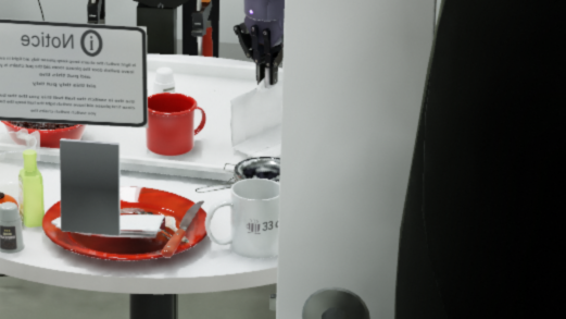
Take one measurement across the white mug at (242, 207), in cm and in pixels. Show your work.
True size ≈ 11.8 cm
Opposite edges: (242, 179), (242, 256)
Size in the image = 256 − 179 = 77 px
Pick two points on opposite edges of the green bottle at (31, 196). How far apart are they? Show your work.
True size ≈ 12.4 cm
Opposite edges: (31, 149), (31, 227)
Size in the image = 227 − 149 = 78 px
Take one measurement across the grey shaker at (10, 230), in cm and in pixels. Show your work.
True size ≈ 7.7 cm
Opposite edges: (10, 202), (10, 253)
Size in the image = 253 − 202 = 51 px
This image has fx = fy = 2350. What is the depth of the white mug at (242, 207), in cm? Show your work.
Distance = focal length × true size ÷ size in the image = 2350 × 11.8 ÷ 77 = 360.1 cm
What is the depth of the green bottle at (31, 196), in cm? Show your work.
Distance = focal length × true size ÷ size in the image = 2350 × 12.4 ÷ 78 = 373.6 cm
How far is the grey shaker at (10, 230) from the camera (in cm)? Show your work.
Distance = focal length × true size ÷ size in the image = 2350 × 7.7 ÷ 51 = 354.8 cm
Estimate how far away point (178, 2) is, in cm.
445.4
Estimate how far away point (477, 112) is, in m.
2.601
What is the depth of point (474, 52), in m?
2.582
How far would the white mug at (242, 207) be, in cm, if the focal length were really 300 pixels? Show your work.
Distance = focal length × true size ÷ size in the image = 300 × 11.8 ÷ 77 = 46.0 cm
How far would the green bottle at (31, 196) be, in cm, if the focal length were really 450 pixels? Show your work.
Distance = focal length × true size ÷ size in the image = 450 × 12.4 ÷ 78 = 71.5 cm
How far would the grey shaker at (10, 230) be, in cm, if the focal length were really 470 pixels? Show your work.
Distance = focal length × true size ÷ size in the image = 470 × 7.7 ÷ 51 = 71.0 cm
